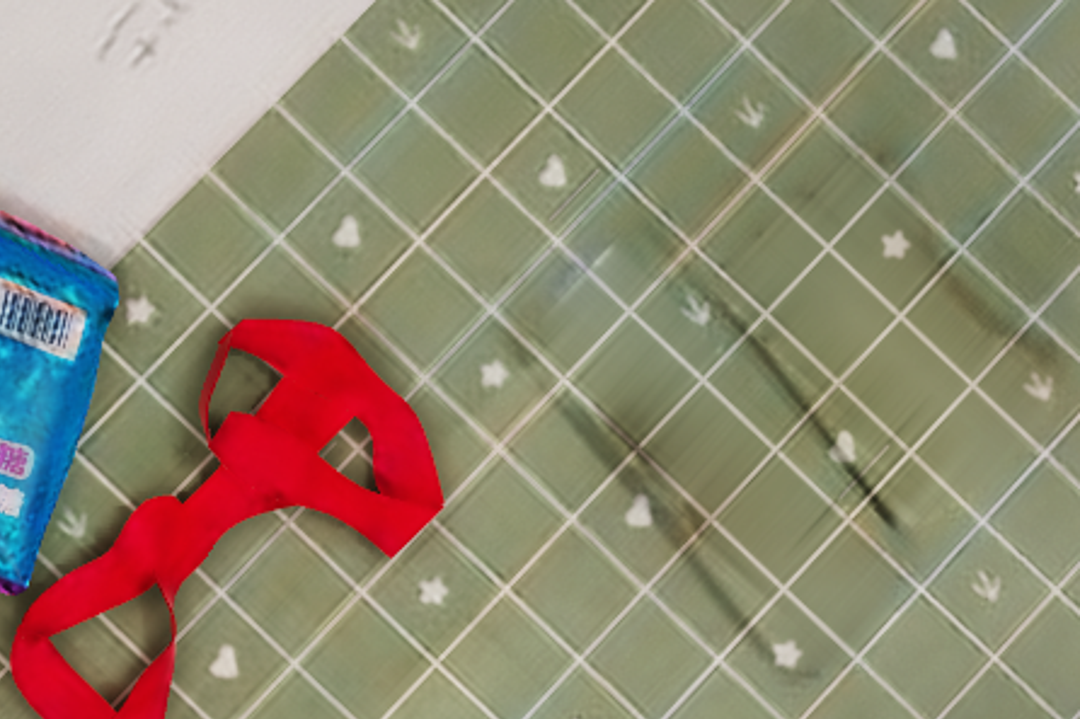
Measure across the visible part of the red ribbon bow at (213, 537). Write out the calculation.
Real size ≈ 23.6 cm
Edge pixels: (34, 709), (380, 378)
Apparent size = √((380 - 34)² + (709 - 378)²) = 479 px
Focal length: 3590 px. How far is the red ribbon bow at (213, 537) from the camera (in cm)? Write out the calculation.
Depth = focal length × real size / apparent size = 3590 × 23.6 / 479 = 176.9 cm
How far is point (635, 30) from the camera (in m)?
1.821
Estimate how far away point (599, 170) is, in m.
1.810
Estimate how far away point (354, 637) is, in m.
1.768
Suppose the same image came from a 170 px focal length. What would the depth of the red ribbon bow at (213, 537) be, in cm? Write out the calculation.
Depth = focal length × real size / apparent size = 170 × 23.6 / 479 = 8.4 cm
